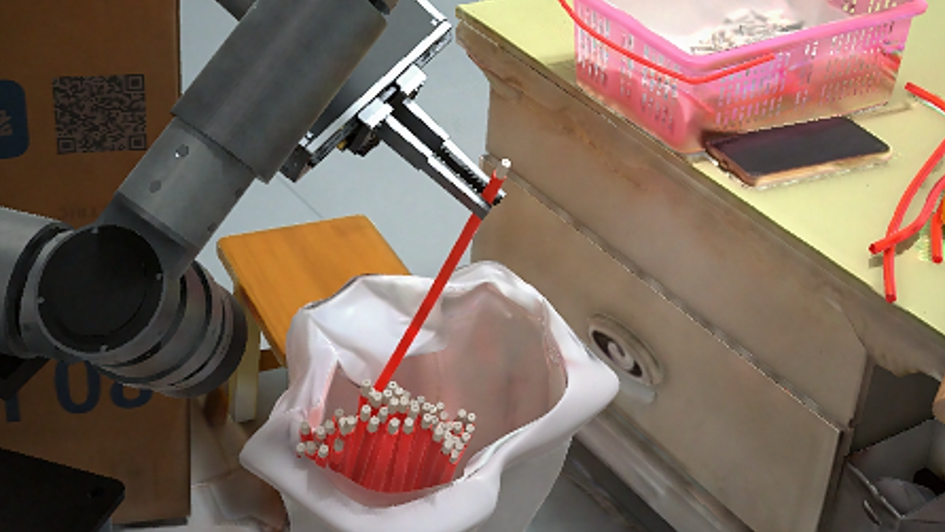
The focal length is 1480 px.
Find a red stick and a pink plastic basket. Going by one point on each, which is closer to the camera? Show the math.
Red stick: pixel (473, 223), depth ≈ 103.6 cm
Pink plastic basket: pixel (615, 37), depth ≈ 140.1 cm
Depths: 103.6 < 140.1
Closer: red stick
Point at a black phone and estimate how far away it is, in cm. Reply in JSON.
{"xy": [801, 147], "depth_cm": 138.5}
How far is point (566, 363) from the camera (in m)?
1.338
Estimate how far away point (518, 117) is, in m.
1.643
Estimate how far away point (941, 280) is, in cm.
122.3
